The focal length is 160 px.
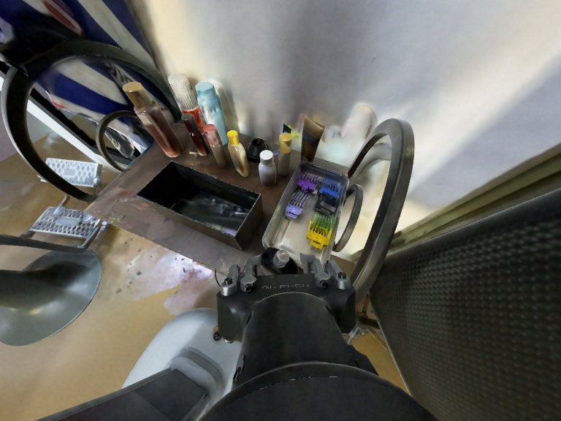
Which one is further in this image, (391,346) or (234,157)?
(234,157)

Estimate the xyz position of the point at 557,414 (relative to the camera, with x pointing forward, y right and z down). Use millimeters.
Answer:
(117, 197, 145)

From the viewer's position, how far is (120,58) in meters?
0.386

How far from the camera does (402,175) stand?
0.182 metres

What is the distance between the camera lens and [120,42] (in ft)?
1.269

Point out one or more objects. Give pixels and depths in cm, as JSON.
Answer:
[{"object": "small white bottle", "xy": [264, 173], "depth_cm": 40.9}, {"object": "lavender guide comb", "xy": [292, 207], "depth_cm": 39.5}, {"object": "black storage box", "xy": [205, 196], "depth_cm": 43.3}, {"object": "brown squeeze tube", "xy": [310, 126], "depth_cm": 38.8}, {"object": "reddish-brown bottle", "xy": [149, 118], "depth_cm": 39.5}]

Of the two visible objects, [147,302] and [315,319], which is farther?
[147,302]

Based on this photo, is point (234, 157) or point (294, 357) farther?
point (234, 157)

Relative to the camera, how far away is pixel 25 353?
35.84 inches

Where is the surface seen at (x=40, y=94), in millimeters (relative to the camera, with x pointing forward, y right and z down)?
(835, -1218, -588)

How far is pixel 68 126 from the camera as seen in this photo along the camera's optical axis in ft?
3.274

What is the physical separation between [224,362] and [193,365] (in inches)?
5.01

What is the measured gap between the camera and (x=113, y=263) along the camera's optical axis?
1.144 metres

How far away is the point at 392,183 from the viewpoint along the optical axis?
18.6 cm

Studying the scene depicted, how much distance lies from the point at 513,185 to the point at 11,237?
1901 millimetres

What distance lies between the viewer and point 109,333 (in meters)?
0.960

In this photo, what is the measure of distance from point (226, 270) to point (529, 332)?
379 millimetres

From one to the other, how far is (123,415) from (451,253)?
66.3 centimetres
